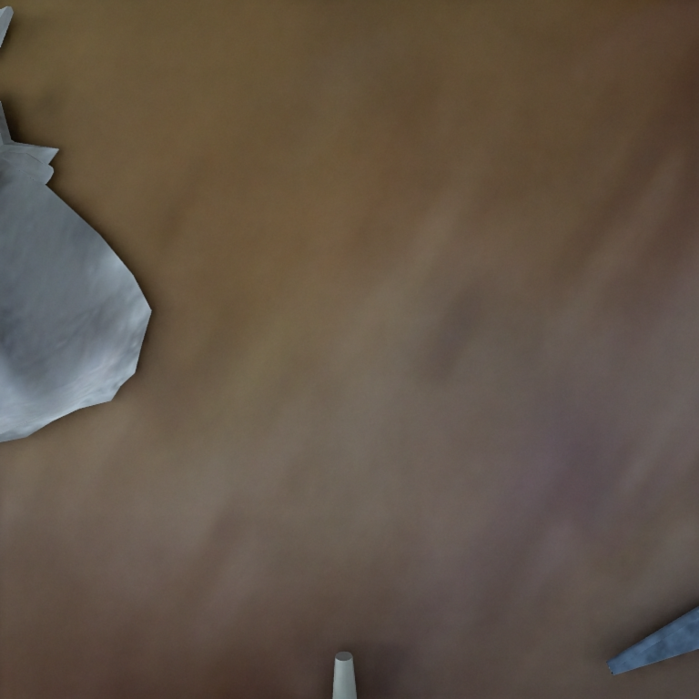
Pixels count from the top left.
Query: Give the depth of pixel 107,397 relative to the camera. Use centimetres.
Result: About 9 cm.
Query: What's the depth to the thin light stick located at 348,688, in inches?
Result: About 4 in.
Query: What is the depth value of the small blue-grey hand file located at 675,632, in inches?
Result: About 4 in.
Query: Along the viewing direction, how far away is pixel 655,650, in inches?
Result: About 4 in.
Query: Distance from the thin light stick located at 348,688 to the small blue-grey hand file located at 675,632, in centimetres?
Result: About 4 cm.
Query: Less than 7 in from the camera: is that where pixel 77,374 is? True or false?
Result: True.
